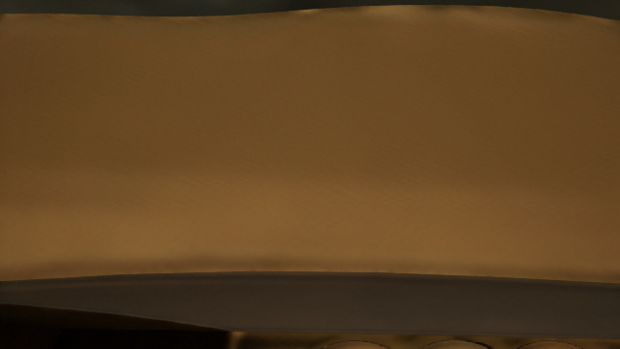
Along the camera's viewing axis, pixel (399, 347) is 19.3 cm out.
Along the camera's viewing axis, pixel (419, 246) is 10.8 cm out.
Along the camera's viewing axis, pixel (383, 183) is 11.5 cm out.
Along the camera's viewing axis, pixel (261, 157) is 11.8 cm out.
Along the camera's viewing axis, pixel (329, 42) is 13.7 cm out.
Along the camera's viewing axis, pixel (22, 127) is 12.1 cm out.
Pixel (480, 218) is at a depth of 11.0 cm.
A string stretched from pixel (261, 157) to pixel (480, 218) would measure 4.7 cm.
